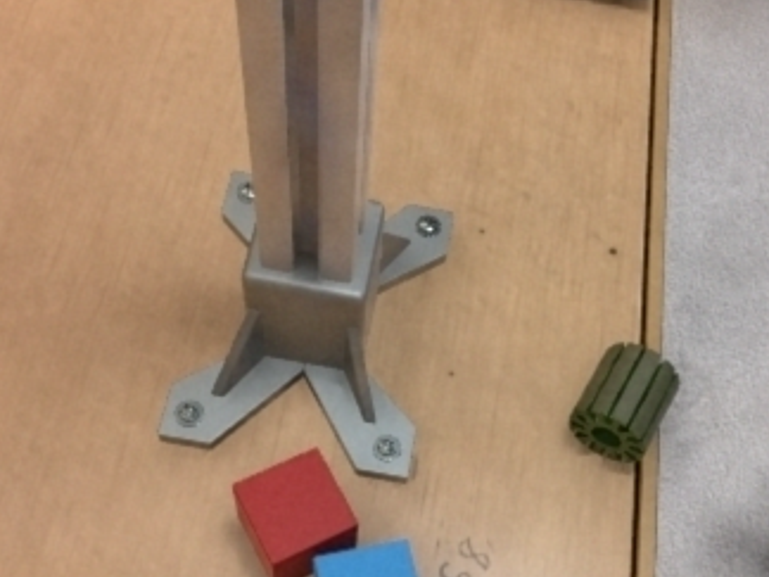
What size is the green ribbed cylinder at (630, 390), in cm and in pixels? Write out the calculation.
True span ≈ 5.6 cm
Endpoints: (597, 453), (652, 350)
Span in the image = sqrt((652 - 597)^2 + (453 - 350)^2) = 117 px
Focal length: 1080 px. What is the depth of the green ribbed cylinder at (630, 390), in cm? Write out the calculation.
Distance from the camera = focal length * true span / span in the image = 1080 * 5.6 / 117 = 51.7 cm
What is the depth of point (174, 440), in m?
0.496
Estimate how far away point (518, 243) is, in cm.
57.2
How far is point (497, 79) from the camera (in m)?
0.616
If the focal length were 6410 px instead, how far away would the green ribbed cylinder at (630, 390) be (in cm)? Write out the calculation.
Distance from the camera = focal length * true span / span in the image = 6410 * 5.6 / 117 = 306.8 cm
